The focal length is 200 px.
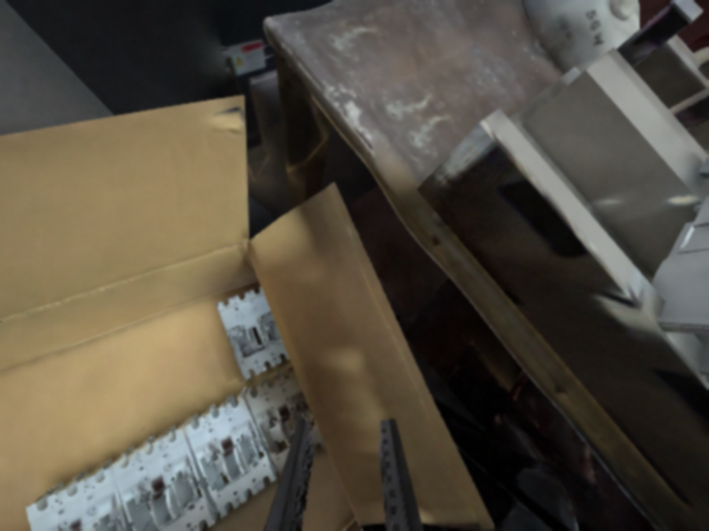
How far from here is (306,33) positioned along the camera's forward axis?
156 millimetres

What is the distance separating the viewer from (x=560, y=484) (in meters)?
0.59

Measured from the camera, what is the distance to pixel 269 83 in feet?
2.56

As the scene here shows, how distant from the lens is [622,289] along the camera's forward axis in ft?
0.23

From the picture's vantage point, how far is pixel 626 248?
0.444ft

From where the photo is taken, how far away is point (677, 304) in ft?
0.23

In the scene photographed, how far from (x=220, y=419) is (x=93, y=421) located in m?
0.18

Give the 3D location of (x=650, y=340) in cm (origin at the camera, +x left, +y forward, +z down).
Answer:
(-10.5, 7.3, 2.7)

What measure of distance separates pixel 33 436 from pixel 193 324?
0.21m

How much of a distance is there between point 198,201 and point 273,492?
387mm

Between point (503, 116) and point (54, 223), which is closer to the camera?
point (503, 116)

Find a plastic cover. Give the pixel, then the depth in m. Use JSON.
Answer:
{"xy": [172, 455], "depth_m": 0.268}

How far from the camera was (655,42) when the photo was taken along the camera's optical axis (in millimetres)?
114

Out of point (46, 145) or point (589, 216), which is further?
point (46, 145)

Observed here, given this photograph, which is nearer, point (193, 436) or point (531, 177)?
point (531, 177)

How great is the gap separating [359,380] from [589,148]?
0.23 meters

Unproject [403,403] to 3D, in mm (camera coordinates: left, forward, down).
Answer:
(-40, 166, 112)

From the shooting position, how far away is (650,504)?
15.3 centimetres
